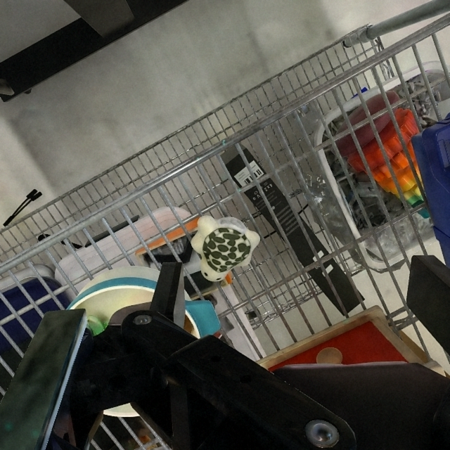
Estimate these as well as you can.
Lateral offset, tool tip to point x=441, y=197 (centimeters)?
16.8 right
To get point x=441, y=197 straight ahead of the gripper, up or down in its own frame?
down
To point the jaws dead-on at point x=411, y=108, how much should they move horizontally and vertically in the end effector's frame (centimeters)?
15.1 right / 4.7 up
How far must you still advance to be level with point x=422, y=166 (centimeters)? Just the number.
22.4
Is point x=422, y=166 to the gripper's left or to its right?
right
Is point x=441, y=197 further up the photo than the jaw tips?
yes
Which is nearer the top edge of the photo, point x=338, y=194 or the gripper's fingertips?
point x=338, y=194
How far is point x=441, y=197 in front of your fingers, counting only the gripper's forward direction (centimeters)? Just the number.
19.7
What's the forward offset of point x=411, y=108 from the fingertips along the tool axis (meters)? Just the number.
0.242
